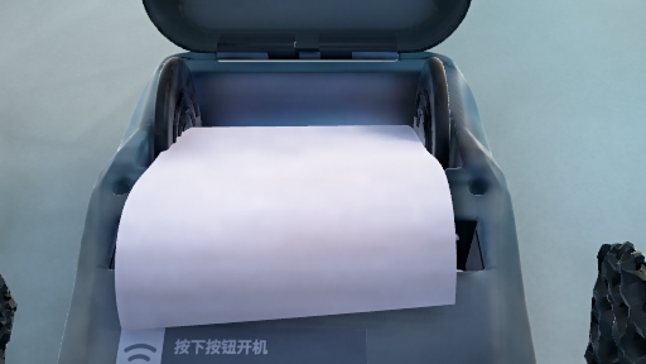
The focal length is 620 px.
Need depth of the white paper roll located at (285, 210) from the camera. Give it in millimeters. around 105 millimeters
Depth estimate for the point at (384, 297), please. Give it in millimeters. around 101 millimeters
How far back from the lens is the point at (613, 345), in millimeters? around 90 millimeters
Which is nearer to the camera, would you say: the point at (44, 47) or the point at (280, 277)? the point at (280, 277)
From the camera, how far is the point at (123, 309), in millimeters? around 105 millimeters
